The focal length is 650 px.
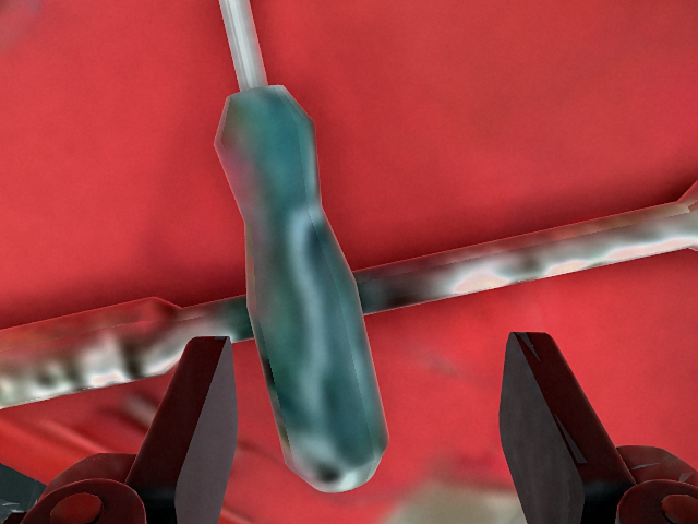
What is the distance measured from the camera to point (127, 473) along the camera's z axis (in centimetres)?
7.9

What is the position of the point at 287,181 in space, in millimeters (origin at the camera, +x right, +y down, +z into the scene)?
(-14, -18, 150)

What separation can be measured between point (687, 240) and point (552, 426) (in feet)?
0.365

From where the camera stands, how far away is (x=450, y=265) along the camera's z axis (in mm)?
176

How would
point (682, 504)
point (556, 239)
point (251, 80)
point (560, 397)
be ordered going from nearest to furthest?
point (682, 504), point (560, 397), point (251, 80), point (556, 239)

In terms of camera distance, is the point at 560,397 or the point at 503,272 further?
the point at 503,272

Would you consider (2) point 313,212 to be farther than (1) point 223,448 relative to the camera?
Yes

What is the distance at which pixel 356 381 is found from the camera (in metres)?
0.157

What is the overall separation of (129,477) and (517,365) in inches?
2.31

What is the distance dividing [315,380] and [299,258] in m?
0.029

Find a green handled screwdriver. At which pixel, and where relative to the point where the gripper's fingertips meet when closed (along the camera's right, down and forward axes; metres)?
(273,180), offset (-0.021, -0.038, 0.036)

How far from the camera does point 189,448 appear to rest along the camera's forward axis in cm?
8.0

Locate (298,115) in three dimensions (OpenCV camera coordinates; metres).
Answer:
(-0.012, -0.034, 0.152)

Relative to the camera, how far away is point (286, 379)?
0.509 ft

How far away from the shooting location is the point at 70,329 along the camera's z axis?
0.600 feet

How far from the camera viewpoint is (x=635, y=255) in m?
0.175

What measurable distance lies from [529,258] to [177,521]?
124 millimetres

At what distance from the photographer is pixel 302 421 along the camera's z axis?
15.6 cm
